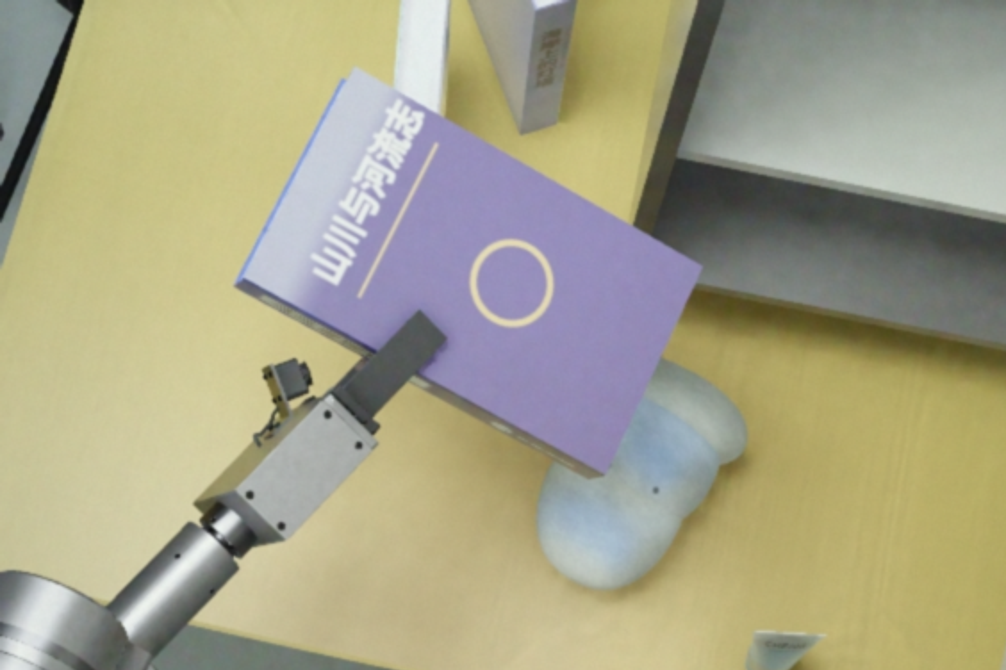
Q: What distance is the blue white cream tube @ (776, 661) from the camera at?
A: 6.0 ft.
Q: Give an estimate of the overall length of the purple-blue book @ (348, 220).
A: 0.9 ft.
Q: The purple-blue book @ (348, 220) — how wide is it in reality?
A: 0.5 ft.
